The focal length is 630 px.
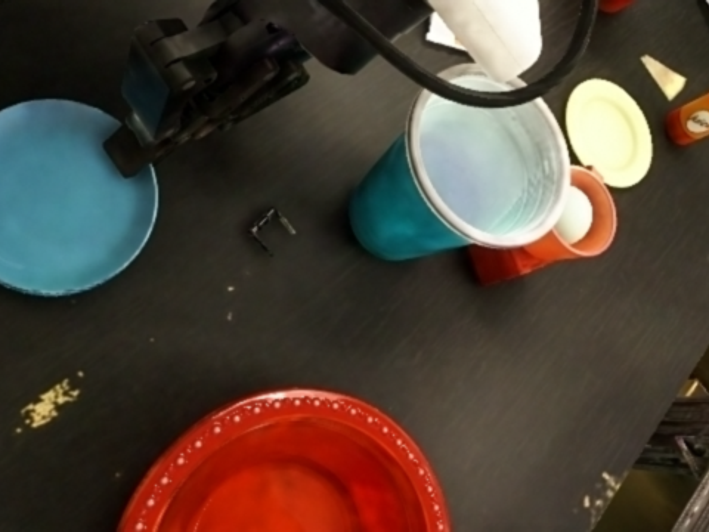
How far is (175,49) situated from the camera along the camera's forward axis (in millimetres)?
246

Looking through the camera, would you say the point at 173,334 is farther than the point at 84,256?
Yes

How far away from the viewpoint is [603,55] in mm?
551

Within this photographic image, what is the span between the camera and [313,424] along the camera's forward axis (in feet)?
1.124

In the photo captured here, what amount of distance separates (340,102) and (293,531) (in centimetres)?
27.4

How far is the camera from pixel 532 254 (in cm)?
41.3

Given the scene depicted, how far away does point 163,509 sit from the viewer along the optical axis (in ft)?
0.959

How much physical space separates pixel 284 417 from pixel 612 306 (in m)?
0.301

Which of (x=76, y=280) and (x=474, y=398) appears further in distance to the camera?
(x=474, y=398)

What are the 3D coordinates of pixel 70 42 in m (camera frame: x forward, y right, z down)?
(0.368, -0.163, -0.129)

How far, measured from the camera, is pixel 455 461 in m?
0.411

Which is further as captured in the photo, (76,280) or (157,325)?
(157,325)

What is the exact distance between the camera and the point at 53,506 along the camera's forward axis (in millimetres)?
319

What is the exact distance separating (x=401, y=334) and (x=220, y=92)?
198 mm

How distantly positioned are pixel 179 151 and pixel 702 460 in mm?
492

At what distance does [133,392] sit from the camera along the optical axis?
344mm

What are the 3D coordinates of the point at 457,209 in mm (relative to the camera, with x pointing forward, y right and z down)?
(414, 68, -38)
